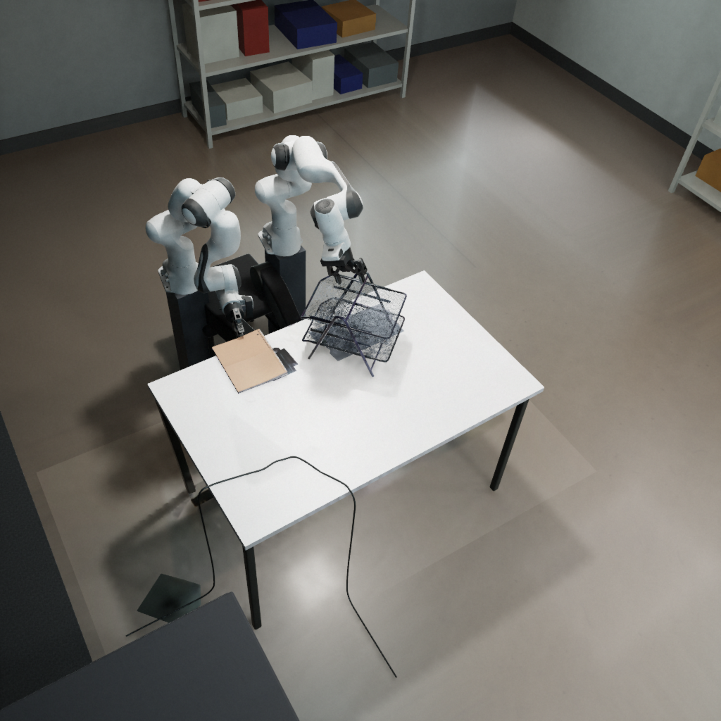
- Now find how far the black mesh file tray seen at x=324, y=332 is from the spiral notebook seen at x=239, y=363. (in feet)
- Roughly 1.2 ft.
- Determine whether pixel x=110, y=673 is positioned farther from the camera than the black mesh file tray seen at x=324, y=332.
- No.
- Compute the depth of the spiral notebook seen at x=239, y=363 in camera coordinates. (in feet)
- 9.3 ft, roughly.
- Would you say pixel x=79, y=650 lies more than 20 ft from where the camera is?
- No.
